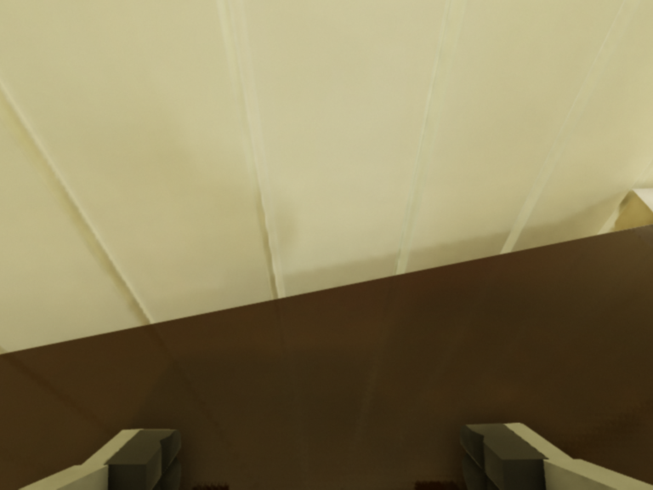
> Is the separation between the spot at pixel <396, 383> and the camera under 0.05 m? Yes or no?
No.
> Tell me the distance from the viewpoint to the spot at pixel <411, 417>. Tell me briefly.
It's about 0.111 m away.
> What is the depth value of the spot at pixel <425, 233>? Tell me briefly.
Looks like 0.190 m.
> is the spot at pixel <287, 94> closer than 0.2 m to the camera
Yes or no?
Yes.
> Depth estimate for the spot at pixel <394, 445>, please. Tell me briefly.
0.104 m, roughly.
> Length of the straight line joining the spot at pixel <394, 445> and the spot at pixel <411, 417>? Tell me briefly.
It comes to 0.012 m.
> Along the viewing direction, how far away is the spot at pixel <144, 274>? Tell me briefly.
It's about 0.148 m away.
